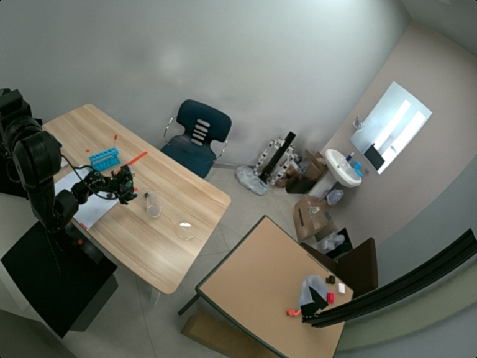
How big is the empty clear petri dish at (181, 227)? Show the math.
Real span ≈ 9.5 cm
Edge pixels: (177, 222), (193, 238)
Span in the image = √((193 − 177)² + (238 − 222)²) = 23 px
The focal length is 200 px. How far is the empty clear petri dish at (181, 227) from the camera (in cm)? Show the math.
Distance from the camera = focal length × real span / span in the image = 200 × 9.5 / 23 = 82.6 cm
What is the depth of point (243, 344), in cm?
90.2
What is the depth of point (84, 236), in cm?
75.3
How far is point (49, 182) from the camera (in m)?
0.308
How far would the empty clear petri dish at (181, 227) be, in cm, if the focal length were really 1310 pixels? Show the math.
Distance from the camera = focal length × real span / span in the image = 1310 × 9.5 / 23 = 541.1 cm
